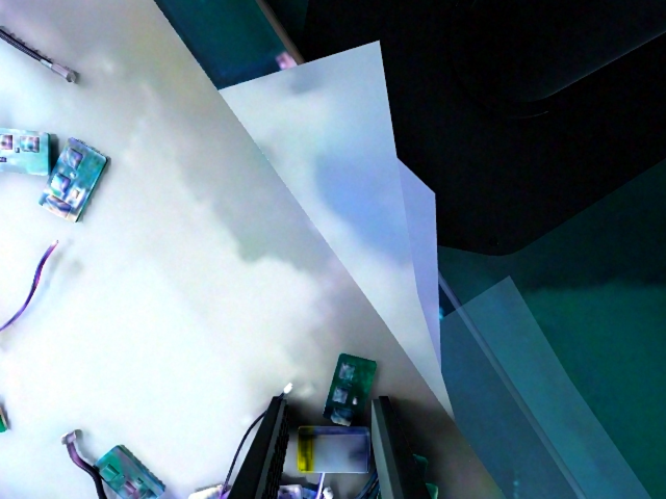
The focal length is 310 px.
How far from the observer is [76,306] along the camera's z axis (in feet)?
0.45

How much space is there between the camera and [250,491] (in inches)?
3.61

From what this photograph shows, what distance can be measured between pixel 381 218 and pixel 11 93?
16.3 centimetres

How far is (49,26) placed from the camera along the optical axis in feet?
0.41

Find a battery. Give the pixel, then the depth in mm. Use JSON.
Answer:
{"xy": [336, 441], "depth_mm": 138}

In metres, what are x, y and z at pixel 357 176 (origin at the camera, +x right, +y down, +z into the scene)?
(0.010, -0.031, 0.131)

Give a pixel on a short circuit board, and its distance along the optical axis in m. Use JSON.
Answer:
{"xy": [35, 160], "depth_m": 0.126}

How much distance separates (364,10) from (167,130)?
0.38m

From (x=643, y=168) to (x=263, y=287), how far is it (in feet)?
1.76

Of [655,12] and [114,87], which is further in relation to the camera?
[655,12]

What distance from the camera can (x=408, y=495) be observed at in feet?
0.30

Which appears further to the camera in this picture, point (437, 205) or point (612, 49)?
point (437, 205)

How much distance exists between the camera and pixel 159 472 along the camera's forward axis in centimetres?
14.6

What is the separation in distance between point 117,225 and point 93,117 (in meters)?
0.04

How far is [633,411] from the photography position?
2.857ft

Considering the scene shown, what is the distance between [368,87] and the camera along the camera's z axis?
0.13m

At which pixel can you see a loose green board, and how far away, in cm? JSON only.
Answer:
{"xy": [67, 178], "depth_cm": 12.8}

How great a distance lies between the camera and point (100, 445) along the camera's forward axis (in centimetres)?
14.5

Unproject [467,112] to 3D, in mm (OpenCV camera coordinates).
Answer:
(177, -180, 401)

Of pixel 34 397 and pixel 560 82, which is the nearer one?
pixel 34 397
